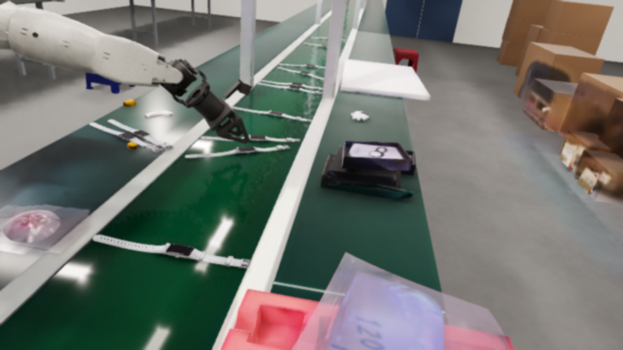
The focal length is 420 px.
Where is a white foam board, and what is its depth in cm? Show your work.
Location: (370, 72)
Edge pixels: (342, 74), (423, 84)
Span in the image = √((423 - 342)² + (84 - 74)²) = 82 px
True span ≈ 36.1 cm
Distance = focal length · true span / span in the image = 420 · 36.1 / 82 = 184.9 cm
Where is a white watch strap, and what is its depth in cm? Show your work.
Location: (221, 154)
Edge pixels: (185, 156), (288, 146)
Span in the image = √((288 - 185)² + (156 - 146)²) = 103 px
True span ≈ 27.1 cm
Distance = focal length · true span / span in the image = 420 · 27.1 / 103 = 110.5 cm
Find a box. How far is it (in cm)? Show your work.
Location: (366, 158)
Edge pixels: (342, 154), (410, 157)
Span in the image = √((410 - 342)² + (157 - 154)²) = 68 px
True span ≈ 15.8 cm
Distance = focal length · true span / span in the image = 420 · 15.8 / 68 = 97.6 cm
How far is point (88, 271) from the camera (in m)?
0.637
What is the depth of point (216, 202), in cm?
84.7
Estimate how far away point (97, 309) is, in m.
0.573
